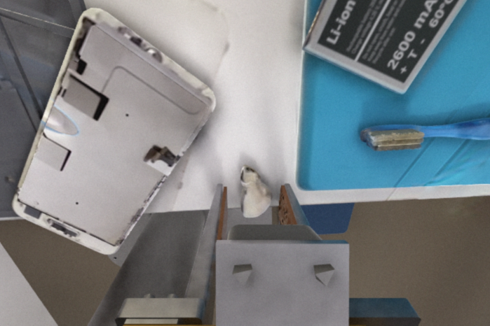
In the wrist camera, up or down from the end effector centerline, how far is pixel [17, 104]?
6.5 cm up
Tell me the along-axis distance from the gripper's tips to pixel [17, 104].
approximately 0.5 cm
does the gripper need to shift left to line up with pixel [17, 104]
Answer yes or no.
yes
